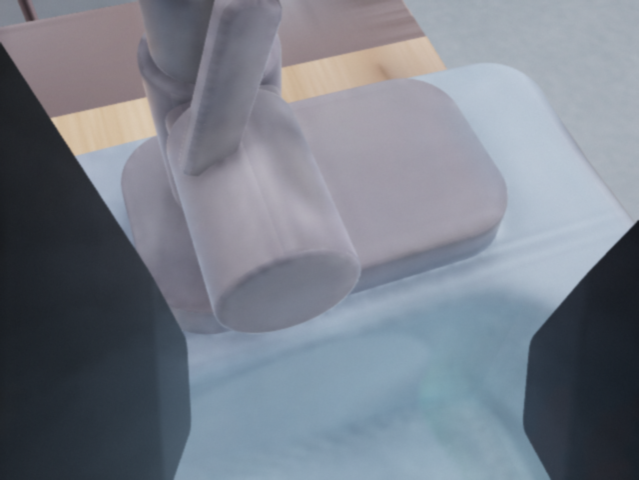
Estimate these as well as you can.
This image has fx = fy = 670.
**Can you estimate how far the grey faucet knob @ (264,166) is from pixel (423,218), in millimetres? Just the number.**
58

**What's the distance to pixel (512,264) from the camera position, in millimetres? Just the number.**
163

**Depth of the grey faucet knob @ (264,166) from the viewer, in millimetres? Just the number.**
109

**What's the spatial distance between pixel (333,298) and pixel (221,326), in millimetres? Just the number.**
40

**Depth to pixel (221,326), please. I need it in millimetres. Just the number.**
147

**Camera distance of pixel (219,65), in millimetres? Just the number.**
94

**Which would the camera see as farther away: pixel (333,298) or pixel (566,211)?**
pixel (566,211)

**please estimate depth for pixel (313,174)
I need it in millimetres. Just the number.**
113

